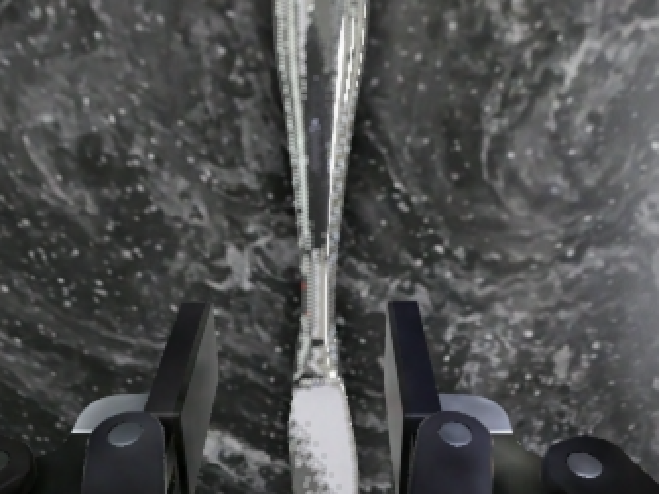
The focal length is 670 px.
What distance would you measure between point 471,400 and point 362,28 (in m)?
0.081

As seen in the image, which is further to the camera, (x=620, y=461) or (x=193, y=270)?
(x=193, y=270)

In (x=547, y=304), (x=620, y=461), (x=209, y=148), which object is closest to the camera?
(x=620, y=461)

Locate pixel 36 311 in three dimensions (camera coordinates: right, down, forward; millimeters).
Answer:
(-82, 18, 188)

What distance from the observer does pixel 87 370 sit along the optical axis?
0.648ft

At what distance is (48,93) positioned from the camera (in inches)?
6.29

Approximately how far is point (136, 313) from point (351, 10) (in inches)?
4.02

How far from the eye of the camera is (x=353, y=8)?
142 mm

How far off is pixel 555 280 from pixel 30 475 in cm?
13.6

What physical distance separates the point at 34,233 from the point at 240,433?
0.085 meters

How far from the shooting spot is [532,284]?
18.5 centimetres

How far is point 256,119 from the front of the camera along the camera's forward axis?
6.41 inches

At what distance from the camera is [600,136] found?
165 mm

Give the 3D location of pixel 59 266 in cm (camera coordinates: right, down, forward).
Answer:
(-7.3, 0.5, 18.2)

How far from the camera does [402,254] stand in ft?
0.592

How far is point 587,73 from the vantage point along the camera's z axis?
15.8 centimetres

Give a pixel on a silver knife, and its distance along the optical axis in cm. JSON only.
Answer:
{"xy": [319, 144], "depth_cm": 15.5}

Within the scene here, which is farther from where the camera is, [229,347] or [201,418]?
[229,347]
